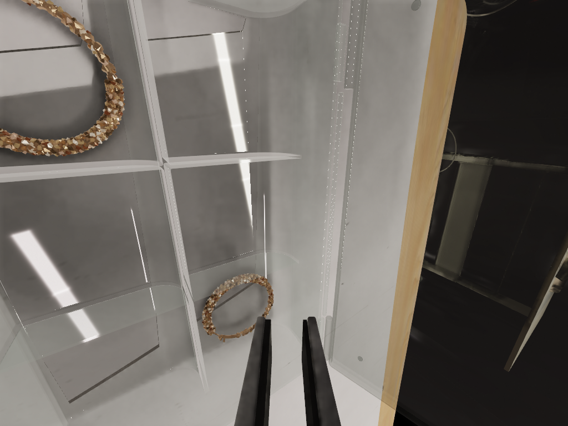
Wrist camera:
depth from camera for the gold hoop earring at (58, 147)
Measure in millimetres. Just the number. 75
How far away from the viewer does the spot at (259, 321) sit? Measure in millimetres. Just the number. 113
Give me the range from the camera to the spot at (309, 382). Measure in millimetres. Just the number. 87
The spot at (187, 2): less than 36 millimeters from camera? No.
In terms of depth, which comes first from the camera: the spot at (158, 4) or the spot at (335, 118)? spot at (158, 4)
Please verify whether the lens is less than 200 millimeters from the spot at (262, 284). Yes.
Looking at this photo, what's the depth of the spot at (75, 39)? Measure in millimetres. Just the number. 75
